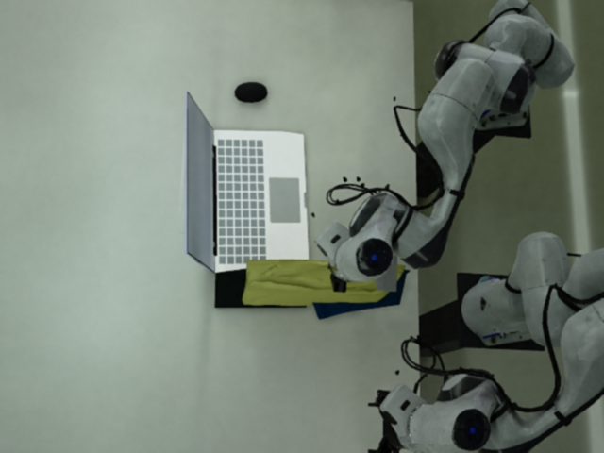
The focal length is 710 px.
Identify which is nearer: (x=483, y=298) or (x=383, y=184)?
(x=483, y=298)

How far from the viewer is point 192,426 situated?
1.72 m

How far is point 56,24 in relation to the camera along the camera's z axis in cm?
193.0

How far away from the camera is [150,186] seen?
6.084 ft

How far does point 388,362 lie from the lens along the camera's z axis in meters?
1.83

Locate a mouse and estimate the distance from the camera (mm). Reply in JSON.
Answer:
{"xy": [247, 92], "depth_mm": 1932}

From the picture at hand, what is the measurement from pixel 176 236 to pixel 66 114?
1.436ft

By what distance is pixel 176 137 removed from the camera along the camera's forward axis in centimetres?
190.0

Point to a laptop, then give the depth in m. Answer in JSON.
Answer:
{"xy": [234, 204], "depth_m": 1.861}

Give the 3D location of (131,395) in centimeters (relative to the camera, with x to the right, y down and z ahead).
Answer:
(-41.1, 40.8, 171.4)

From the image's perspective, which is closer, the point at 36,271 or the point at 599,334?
the point at 599,334

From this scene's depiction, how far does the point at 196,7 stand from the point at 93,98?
397 mm

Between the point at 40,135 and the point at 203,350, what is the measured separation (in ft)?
2.30

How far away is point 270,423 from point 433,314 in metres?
0.75

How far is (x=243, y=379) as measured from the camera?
5.790 feet

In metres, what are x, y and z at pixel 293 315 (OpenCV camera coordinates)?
(-0.021, 0.229, 1.825)

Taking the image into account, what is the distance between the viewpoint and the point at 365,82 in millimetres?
2030

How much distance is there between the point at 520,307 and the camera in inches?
65.46

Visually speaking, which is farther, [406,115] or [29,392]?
[406,115]
